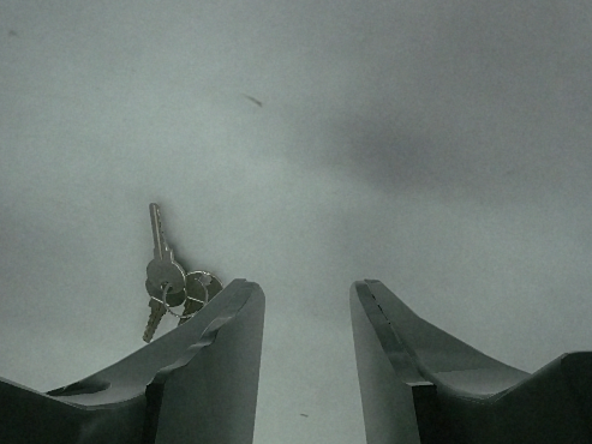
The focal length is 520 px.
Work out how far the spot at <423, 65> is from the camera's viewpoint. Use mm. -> Estimated at 197 millimetres.
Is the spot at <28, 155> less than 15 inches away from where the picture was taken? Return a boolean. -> True
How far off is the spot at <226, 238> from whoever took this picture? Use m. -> I'd estimate 0.234 metres.
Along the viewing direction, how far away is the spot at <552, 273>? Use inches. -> Estimated at 9.2 inches.
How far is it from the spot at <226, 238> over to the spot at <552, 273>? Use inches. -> Straight line: 5.9 inches.
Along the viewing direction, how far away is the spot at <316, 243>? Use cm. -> 23.3 centimetres or so.
